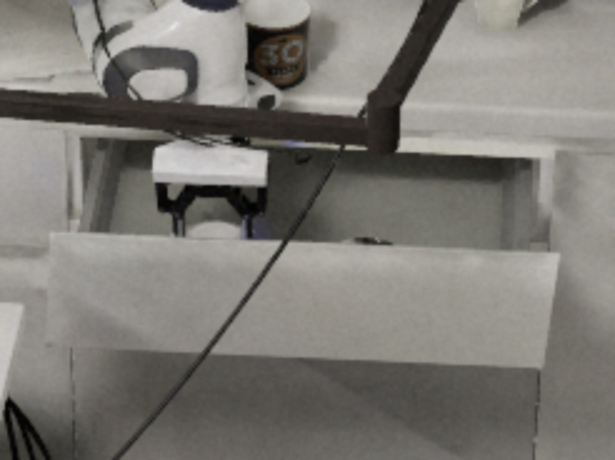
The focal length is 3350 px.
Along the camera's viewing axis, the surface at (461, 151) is 4.10 m out.
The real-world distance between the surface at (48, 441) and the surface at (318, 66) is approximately 0.65 m.
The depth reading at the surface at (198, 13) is 3.81 m.
